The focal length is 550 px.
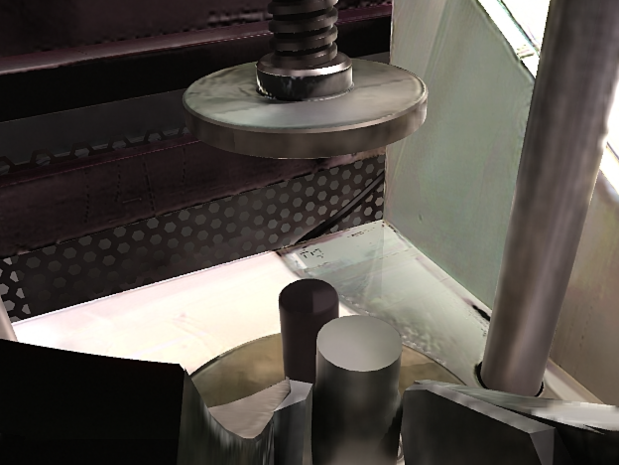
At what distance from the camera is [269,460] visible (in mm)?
45

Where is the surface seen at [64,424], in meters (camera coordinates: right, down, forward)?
(-0.011, 0.008, 0.024)

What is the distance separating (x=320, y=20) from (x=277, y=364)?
0.532 feet

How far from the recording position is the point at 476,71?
0.242m

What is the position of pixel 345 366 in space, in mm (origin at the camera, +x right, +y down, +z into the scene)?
(5, 20, 83)

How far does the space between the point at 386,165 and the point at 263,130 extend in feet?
0.759

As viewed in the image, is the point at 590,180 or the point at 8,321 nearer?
the point at 8,321

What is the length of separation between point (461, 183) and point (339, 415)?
0.669ft

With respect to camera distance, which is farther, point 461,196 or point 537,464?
point 461,196

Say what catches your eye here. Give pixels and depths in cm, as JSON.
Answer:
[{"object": "black cable", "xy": [346, 209], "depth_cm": 38.6}]

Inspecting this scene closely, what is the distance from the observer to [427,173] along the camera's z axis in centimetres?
29.6

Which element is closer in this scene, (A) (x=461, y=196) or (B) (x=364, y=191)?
(A) (x=461, y=196)

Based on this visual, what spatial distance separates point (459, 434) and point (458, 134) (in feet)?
0.727

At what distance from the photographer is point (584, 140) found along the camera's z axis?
168mm

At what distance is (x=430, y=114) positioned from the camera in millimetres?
281

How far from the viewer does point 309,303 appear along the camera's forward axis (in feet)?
0.522

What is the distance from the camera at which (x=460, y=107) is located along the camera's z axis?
0.847ft

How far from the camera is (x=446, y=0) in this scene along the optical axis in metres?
0.248
